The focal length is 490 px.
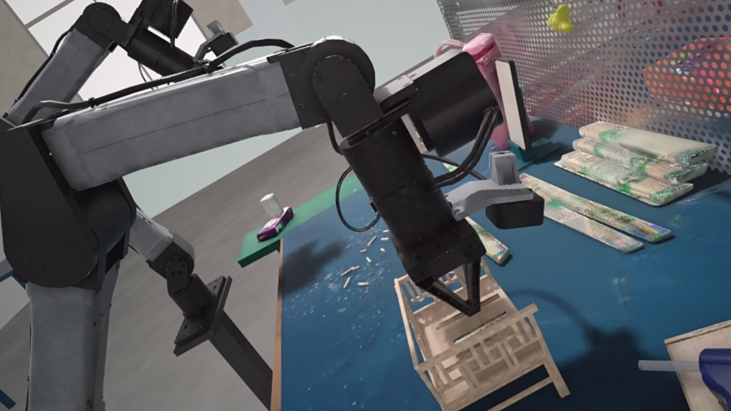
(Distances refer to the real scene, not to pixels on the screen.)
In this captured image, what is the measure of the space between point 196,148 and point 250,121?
0.159 ft

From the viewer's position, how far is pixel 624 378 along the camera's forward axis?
0.399 m

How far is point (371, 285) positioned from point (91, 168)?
0.450m

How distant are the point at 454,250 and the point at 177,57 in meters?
0.661

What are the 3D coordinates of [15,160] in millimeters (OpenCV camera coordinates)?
(-245, -32, 352)

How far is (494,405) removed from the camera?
1.455 ft

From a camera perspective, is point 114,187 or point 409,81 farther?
point 114,187

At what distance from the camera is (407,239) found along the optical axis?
41.8 centimetres

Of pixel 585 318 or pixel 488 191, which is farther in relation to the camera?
pixel 585 318

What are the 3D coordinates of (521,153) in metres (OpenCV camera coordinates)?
(0.259, -0.086, 0.808)

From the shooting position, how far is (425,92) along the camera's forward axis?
1.243ft

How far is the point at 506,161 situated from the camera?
0.438m

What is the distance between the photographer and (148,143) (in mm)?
373

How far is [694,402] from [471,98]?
0.857ft

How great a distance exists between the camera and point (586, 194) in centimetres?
65.2

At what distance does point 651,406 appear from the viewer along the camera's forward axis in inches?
14.49

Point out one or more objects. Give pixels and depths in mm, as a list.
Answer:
- phone (519, 130): 793 mm

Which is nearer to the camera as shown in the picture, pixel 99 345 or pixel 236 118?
pixel 236 118
